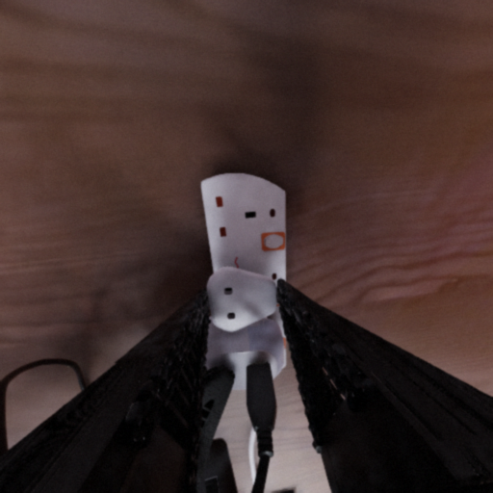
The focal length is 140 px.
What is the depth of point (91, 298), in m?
0.141
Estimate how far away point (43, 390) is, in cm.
16.3
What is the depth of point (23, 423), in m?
0.173
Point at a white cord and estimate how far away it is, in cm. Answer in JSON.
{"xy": [253, 467], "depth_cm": 22.1}
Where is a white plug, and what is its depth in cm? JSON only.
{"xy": [227, 304], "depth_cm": 9.3}
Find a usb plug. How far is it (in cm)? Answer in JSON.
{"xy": [263, 407], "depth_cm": 7.7}
